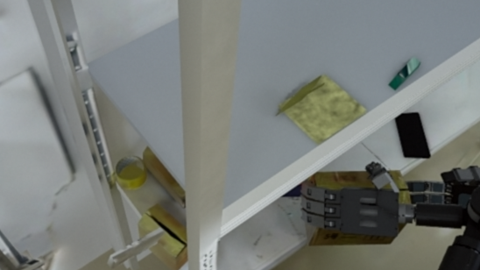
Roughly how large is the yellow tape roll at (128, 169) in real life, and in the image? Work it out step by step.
True size ≈ 10.2 cm
Opposite edges: (131, 156), (131, 190)
Size in the image = 190 - 156 = 34 px
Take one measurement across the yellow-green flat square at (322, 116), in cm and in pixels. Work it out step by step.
True size ≈ 11.1 cm
Opposite edges: (303, 86), (334, 133)
Size in the image = sqrt((334 - 303)^2 + (133 - 86)^2) = 56 px
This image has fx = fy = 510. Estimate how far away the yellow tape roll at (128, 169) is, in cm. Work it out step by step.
Depth = focal length * true size / size in the image = 510 * 10.2 / 34 = 153.0 cm
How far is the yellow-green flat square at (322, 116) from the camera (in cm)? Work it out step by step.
Depth = focal length * true size / size in the image = 510 * 11.1 / 56 = 101.1 cm
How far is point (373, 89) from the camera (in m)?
1.089
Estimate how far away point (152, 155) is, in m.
1.489
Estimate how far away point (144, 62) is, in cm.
114.0
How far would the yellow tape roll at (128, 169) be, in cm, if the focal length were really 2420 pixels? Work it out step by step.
Depth = focal length * true size / size in the image = 2420 * 10.2 / 34 = 726.0 cm
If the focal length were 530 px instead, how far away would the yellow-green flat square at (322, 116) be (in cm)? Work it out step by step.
Depth = focal length * true size / size in the image = 530 * 11.1 / 56 = 105.1 cm
